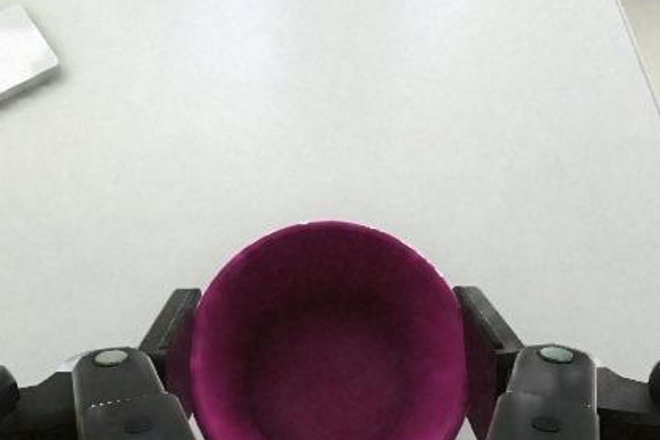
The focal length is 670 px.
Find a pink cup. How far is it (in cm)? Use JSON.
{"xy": [364, 393], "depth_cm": 16.1}
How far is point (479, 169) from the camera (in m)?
0.237
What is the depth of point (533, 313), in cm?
21.7
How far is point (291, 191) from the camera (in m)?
0.233
